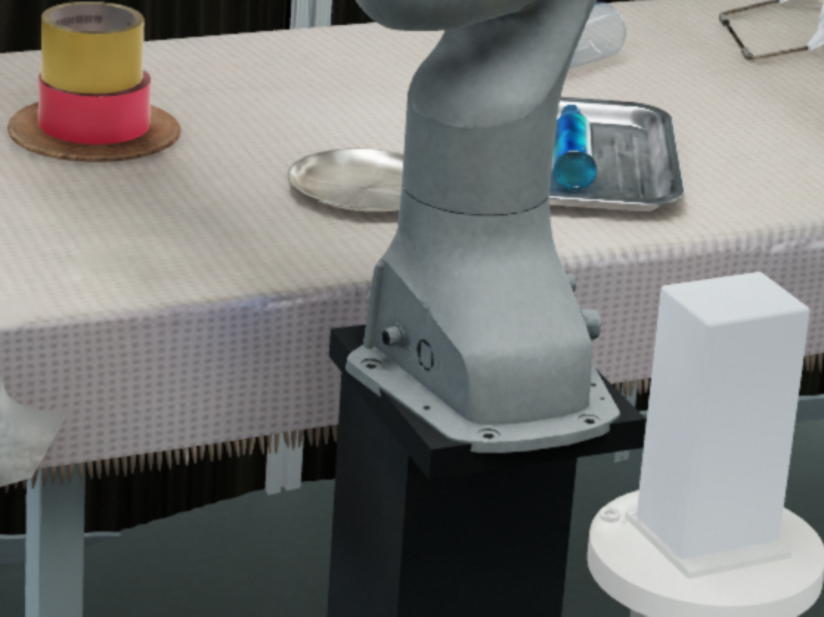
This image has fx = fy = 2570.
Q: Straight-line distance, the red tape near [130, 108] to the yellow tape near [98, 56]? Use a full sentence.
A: The estimated distance from the yellow tape near [98, 56] to the red tape near [130, 108] is 0.06 m.
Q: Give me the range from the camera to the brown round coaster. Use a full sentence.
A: The range from the camera to the brown round coaster is 2.31 m.
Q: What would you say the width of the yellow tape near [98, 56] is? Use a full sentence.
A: From the image, the width of the yellow tape near [98, 56] is estimated at 0.09 m.
